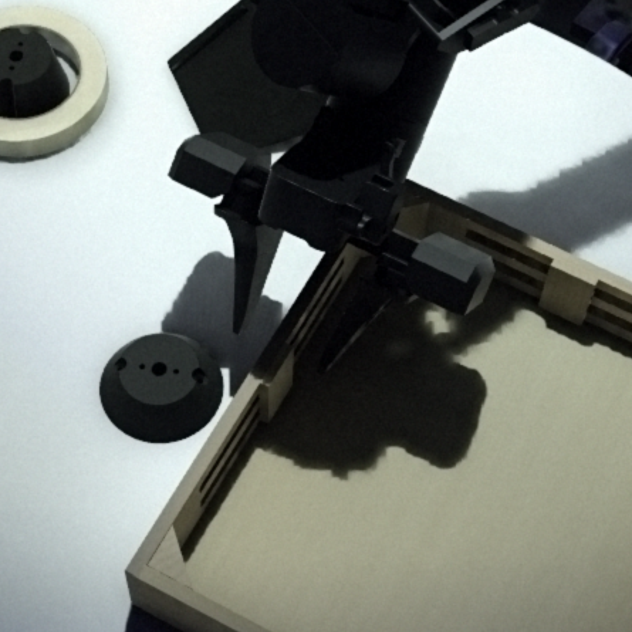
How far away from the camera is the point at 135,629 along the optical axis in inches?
34.25

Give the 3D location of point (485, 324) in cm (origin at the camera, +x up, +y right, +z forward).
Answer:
(-0.5, 10.5, 96.8)

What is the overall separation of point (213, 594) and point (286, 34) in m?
0.317

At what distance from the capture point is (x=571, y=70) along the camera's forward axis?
1.071m

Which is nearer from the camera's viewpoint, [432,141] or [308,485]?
[308,485]

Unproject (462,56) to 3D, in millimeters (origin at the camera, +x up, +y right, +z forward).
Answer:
(180, 101, 1074)

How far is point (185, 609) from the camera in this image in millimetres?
833

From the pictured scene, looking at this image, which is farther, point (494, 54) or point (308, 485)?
point (494, 54)

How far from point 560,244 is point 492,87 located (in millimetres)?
131

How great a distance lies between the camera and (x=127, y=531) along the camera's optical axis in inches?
35.35

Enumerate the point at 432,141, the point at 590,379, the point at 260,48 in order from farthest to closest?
the point at 432,141
the point at 590,379
the point at 260,48

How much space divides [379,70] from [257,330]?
0.226 metres

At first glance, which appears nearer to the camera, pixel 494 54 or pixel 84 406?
pixel 84 406

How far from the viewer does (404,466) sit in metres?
0.920

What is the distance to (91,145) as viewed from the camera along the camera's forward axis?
1028 millimetres

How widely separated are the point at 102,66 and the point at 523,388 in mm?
353

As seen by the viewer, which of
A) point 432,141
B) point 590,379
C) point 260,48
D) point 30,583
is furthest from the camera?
point 432,141

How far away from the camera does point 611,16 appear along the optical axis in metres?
1.259

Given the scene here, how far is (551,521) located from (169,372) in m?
0.240

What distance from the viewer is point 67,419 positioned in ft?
3.055

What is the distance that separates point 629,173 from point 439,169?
0.416 ft

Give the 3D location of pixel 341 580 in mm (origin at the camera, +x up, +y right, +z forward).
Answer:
(-150, 15, 885)

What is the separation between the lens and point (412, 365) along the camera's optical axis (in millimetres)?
953
